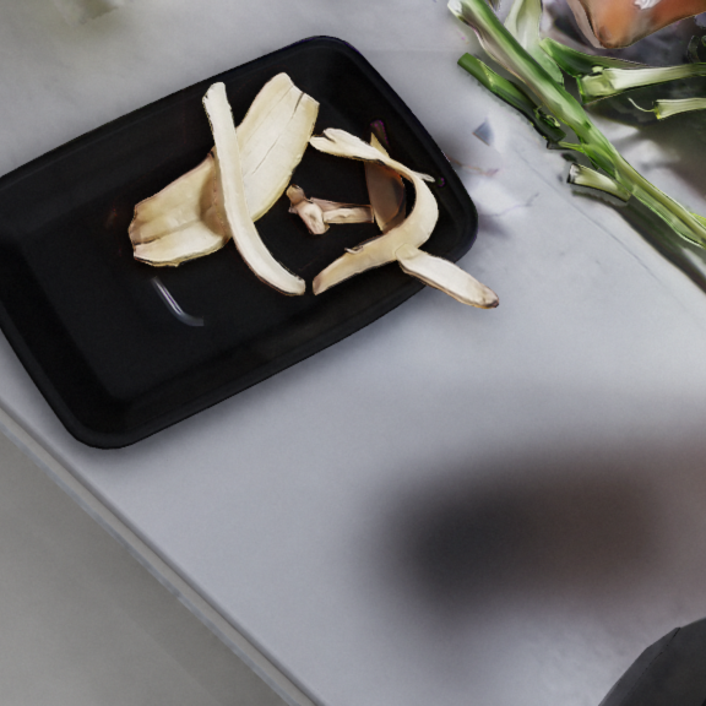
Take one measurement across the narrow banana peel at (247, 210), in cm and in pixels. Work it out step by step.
Physical size ≈ 9.7 cm
Edge pixels: (202, 98), (281, 292)
Size in the image = √((281 − 202)² + (292 − 98)²) = 209 px
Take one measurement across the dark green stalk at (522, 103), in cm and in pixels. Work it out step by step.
Physical size ≈ 6.8 cm
Edge pixels: (464, 53), (564, 139)
Size in the image = √((564 − 464)² + (139 − 53)²) = 132 px
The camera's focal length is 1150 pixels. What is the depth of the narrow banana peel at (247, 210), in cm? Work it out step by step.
Distance = focal length × physical size / size in the image = 1150 × 9.7 / 209 = 53.4 cm
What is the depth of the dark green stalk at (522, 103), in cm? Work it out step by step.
Distance = focal length × physical size / size in the image = 1150 × 6.8 / 132 = 59.2 cm
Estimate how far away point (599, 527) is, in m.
0.49
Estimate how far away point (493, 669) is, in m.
0.47
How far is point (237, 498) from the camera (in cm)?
48.5
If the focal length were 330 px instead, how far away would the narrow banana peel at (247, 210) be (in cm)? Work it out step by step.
Distance = focal length × physical size / size in the image = 330 × 9.7 / 209 = 15.3 cm
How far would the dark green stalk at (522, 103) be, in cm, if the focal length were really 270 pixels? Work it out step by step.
Distance = focal length × physical size / size in the image = 270 × 6.8 / 132 = 13.9 cm
